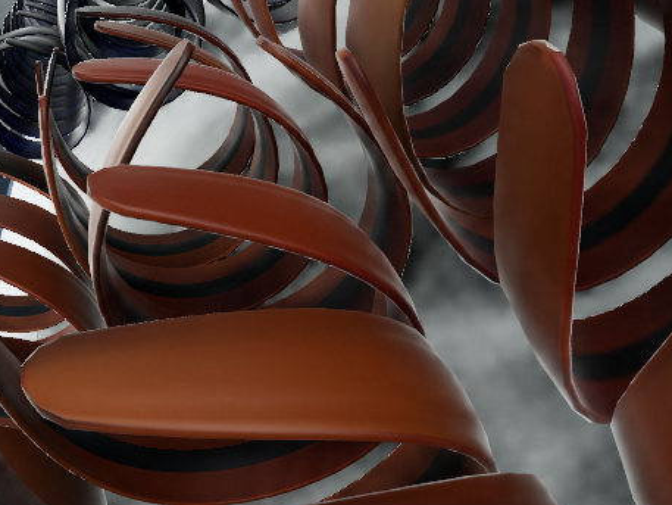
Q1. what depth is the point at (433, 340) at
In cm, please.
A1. roughly 21.2 cm

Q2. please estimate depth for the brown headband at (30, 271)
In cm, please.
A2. roughly 22.7 cm

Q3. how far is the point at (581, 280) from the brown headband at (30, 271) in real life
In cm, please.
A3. roughly 23.7 cm

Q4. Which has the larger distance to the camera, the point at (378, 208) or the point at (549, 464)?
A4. the point at (378, 208)

